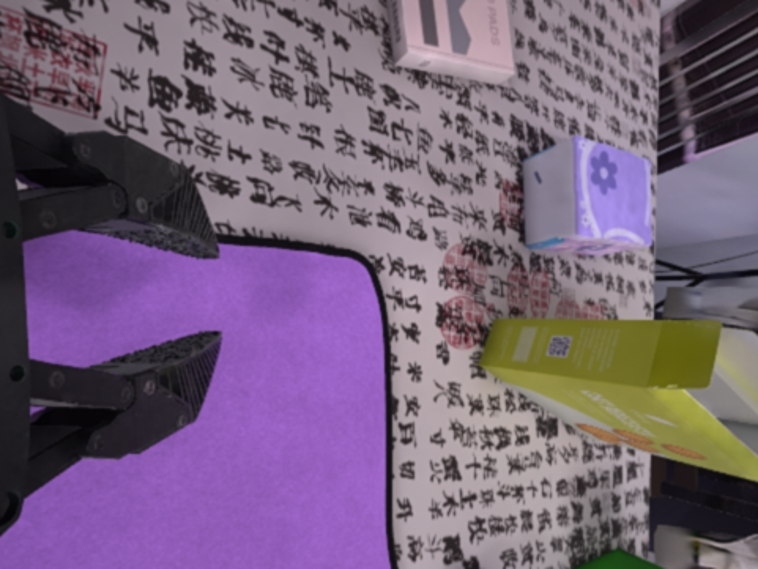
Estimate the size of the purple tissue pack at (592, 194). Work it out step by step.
True size ~ 13.6 cm
Endpoints: (523, 196), (650, 194)
Size in pixels = sqrt((650 - 523)**2 + (196 - 194)**2) = 127 px
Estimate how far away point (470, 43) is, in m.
0.371
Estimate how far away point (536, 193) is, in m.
0.411
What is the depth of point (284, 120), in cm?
30.5
